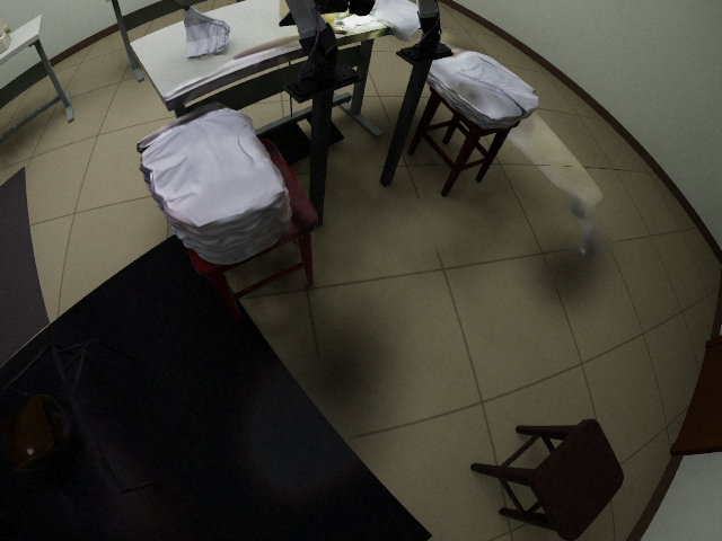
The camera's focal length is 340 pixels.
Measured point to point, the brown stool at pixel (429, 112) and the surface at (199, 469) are 5.8ft apart.
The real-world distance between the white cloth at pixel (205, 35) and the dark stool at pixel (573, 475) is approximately 5.7ft.
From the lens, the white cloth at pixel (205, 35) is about 2.7ft away.
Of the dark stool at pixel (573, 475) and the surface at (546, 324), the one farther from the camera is the surface at (546, 324).
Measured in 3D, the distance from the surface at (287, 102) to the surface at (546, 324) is 6.1ft.
